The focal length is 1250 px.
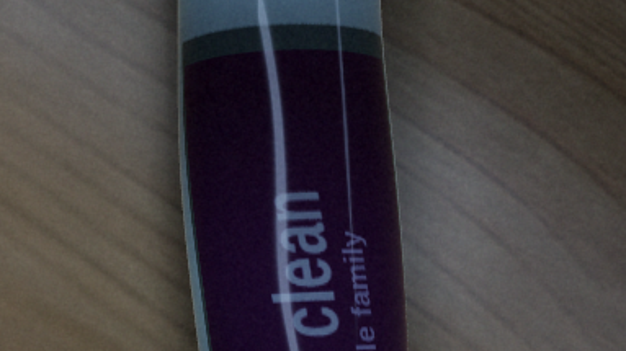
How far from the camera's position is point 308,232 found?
0.624ft

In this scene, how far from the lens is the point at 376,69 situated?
0.666 feet

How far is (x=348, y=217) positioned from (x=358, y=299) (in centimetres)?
1.3

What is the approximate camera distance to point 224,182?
0.634ft

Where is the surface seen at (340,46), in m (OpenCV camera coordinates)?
(0.004, -0.020, 0.199)

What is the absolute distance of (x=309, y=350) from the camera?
0.608 ft

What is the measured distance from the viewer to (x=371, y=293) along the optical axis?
7.55 inches

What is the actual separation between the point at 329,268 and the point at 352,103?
2.7 centimetres

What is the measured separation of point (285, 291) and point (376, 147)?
0.028 meters

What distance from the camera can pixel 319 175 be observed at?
0.632 ft

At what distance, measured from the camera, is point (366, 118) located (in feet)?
0.652

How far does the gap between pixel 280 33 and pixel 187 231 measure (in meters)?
0.034

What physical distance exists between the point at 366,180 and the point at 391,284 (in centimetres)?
1.7

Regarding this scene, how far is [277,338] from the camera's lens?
0.186m

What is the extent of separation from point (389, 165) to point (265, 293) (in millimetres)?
31

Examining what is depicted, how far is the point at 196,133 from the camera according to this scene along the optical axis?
7.78 inches

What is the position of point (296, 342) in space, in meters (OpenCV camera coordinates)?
(-0.002, 0.025, 0.186)

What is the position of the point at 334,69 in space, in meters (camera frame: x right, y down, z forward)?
(0.003, -0.017, 0.197)
